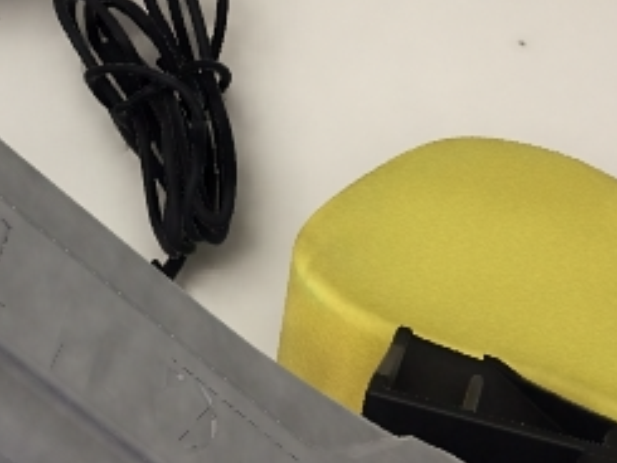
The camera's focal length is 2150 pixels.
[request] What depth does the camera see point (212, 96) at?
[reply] 72.3 cm
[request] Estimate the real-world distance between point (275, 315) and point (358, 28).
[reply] 13.2 cm
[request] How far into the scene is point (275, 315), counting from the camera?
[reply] 70.0 cm
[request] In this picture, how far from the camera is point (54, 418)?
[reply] 29.3 cm
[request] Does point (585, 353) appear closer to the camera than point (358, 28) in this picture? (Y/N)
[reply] Y
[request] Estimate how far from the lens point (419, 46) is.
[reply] 77.2 cm
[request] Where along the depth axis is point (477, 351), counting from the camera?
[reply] 56.5 cm
